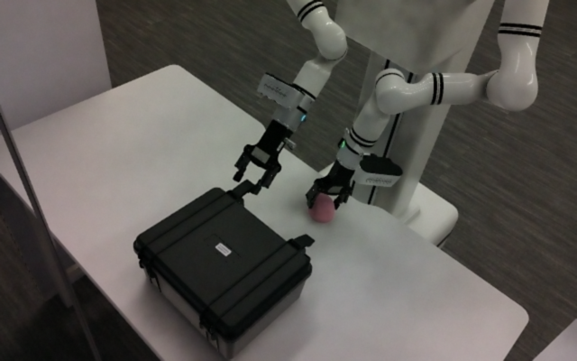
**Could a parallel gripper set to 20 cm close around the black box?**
No.

